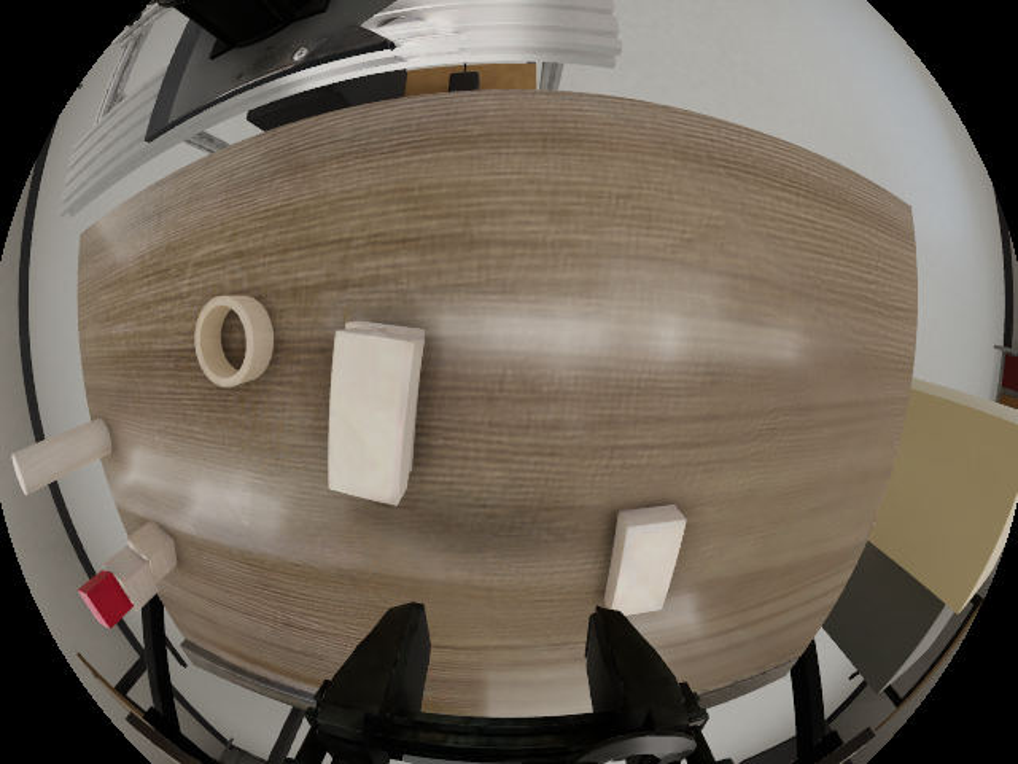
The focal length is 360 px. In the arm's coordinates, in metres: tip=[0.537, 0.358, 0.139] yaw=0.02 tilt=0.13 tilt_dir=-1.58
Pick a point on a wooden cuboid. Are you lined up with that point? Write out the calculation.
Wooden cuboid: pixel (380, 382)
Where the gripper would land: (507, 536)
Error right in the image ≈ -0.040 m
Error up in the image ≈ 0.079 m
Image right, in the arm's axes = (cos(yaw), sin(yaw)) = (cos(0.02), sin(0.02)) = (1.000, 0.020)
Image up, in the arm's axes = (-sin(yaw), cos(yaw)) = (-0.020, 1.000)
Move = error right × image right + error up × image up = -0.040 × (1.000, 0.020) + 0.079 × (-0.020, 1.000) = (-0.042, 0.078) m
Goal = tip + move = (0.537, 0.358) + (-0.042, 0.078) = (0.495, 0.436) m
Distance to move = √((-0.042)² + 0.078²) = 0.089 m
Lined up (within 0.02 m)? 0.089 ≥ 0.02, so no
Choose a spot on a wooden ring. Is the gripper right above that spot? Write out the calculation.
Wooden ring: pixel (240, 304)
Where the gripper would land: (507, 536)
Error right in the image ≈ -0.113 m
Error up in the image ≈ 0.110 m
Image right, in the arm's axes = (cos(yaw), sin(yaw)) = (cos(0.02), sin(0.02)) = (1.000, 0.020)
Image up, in the arm's axes = (-sin(yaw), cos(yaw)) = (-0.020, 1.000)
Move = error right × image right + error up × image up = -0.113 × (1.000, 0.020) + 0.110 × (-0.020, 1.000) = (-0.115, 0.108) m
Goal = tip + move = (0.537, 0.358) + (-0.115, 0.108) = (0.422, 0.466) m
Distance to move = √((-0.115)² + 0.108²) = 0.158 m
Lined up (within 0.02 m)? 0.158 ≥ 0.02, so no
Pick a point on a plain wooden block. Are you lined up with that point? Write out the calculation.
Plain wooden block: pixel (161, 554)
Where the gripper would land: (507, 536)
Error right in the image ≈ -0.251 m
Error up in the image ≈ -0.050 m
Image right, in the arm's axes = (cos(yaw), sin(yaw)) = (cos(0.02), sin(0.02)) = (1.000, 0.020)
Image up, in the arm's axes = (-sin(yaw), cos(yaw)) = (-0.020, 1.000)
Move = error right × image right + error up × image up = -0.251 × (1.000, 0.020) + (-0.050) × (-0.020, 1.000) = (-0.250, -0.055) m
Goal = tip + move = (0.537, 0.358) + (-0.250, -0.055) = (0.287, 0.303) m
Distance to move = √((-0.250)² + (-0.055)²) = 0.256 m
Lined up (within 0.02 m)? 0.256 ≥ 0.02, so no
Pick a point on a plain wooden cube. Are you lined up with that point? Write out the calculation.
Plain wooden cube: pixel (145, 564)
Where the gripper would land: (507, 536)
Error right in the image ≈ -0.252 m
Error up in the image ≈ -0.048 m
Image right, in the arm's axes = (cos(yaw), sin(yaw)) = (cos(0.02), sin(0.02)) = (1.000, 0.020)
Image up, in the arm's axes = (-sin(yaw), cos(yaw)) = (-0.020, 1.000)
Move = error right × image right + error up × image up = -0.252 × (1.000, 0.020) + (-0.048) × (-0.020, 1.000) = (-0.251, -0.053) m
Goal = tip + move = (0.537, 0.358) + (-0.251, -0.053) = (0.286, 0.305) m
Distance to move = √((-0.251)² + (-0.053)²) = 0.257 m
Lined up (within 0.02 m)? 0.257 ≥ 0.02, so no
